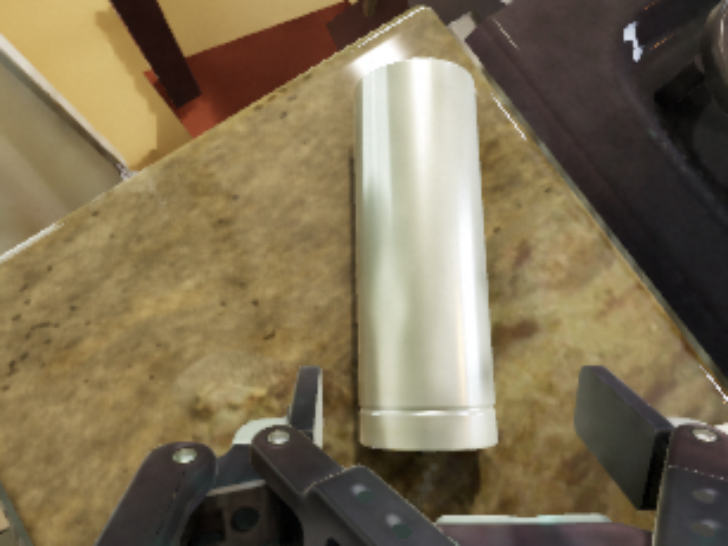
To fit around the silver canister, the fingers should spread 2.0 in.
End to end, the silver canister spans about 5.9 in.
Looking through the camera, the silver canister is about 7.6 in away.
